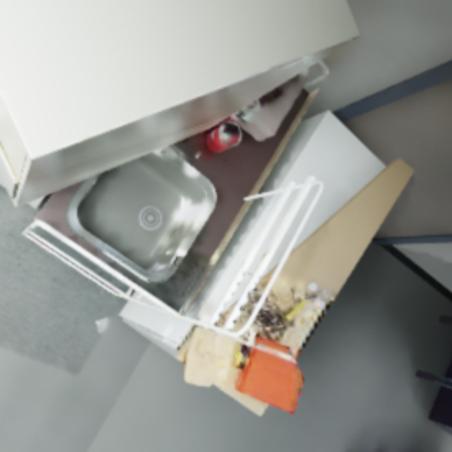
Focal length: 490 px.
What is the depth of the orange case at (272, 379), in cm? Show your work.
True span ≈ 20.2 cm
Opposite edges: (263, 402), (286, 347)
Apparent span = √((286 - 263)² + (402 - 347)²) = 60 px
Distance = focal length · true span / apparent span = 490 · 20.2 / 60 = 165.0 cm
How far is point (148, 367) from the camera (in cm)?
245.7
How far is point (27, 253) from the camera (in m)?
2.287
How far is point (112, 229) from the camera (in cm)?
171.9
